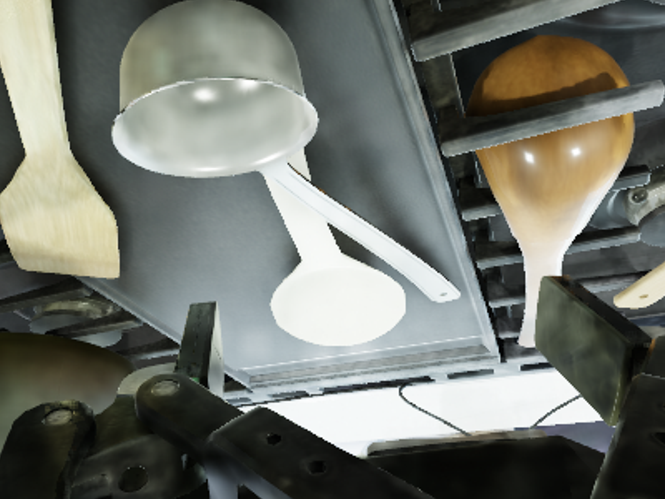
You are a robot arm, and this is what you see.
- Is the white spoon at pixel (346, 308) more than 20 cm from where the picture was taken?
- Yes.
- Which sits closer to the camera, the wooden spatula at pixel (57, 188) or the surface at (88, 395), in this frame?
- The wooden spatula at pixel (57, 188).
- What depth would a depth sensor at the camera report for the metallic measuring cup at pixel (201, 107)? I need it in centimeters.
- 22.7 cm.
